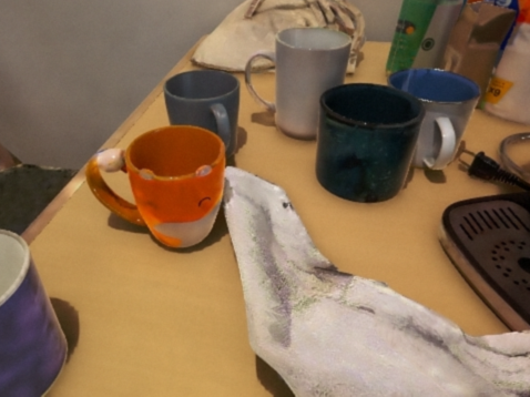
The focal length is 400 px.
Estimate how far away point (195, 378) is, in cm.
27.4
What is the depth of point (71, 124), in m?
1.17
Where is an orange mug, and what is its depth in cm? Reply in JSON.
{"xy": [175, 170], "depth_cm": 40.1}
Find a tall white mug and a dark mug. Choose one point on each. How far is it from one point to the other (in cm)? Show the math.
Tall white mug: pixel (327, 56), depth ≈ 45.6 cm
Dark mug: pixel (354, 129), depth ≈ 37.7 cm
Gap across the image ≈ 8.8 cm
Depth gap = 45.6 − 37.7 = 7.9 cm
Straight-line distance = √(gap across the image² + depth gap²) = √(8.8² + 7.9²) = 11.8 cm
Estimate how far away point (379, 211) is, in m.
0.41
